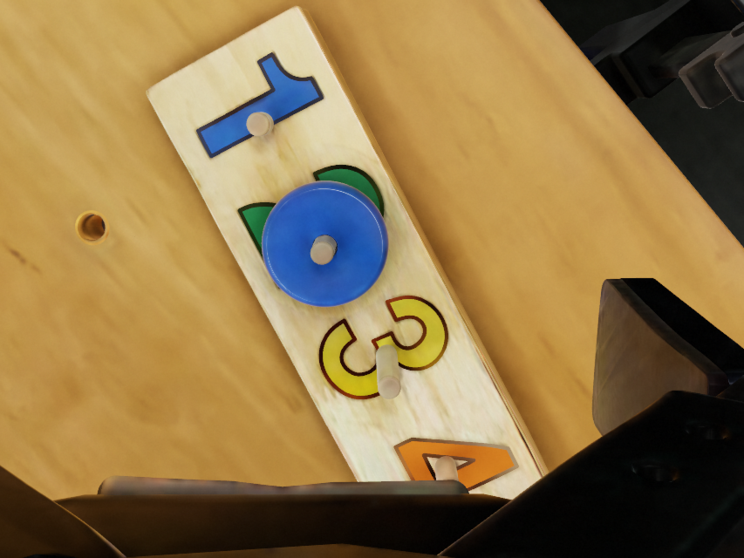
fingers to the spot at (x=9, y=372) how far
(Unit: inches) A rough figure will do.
8
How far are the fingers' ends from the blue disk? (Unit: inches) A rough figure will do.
6
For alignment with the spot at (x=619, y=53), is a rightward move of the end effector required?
yes
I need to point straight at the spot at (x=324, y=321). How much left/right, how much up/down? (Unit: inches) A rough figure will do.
right by 0 and down by 2
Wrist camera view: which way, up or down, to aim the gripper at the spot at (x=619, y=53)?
up
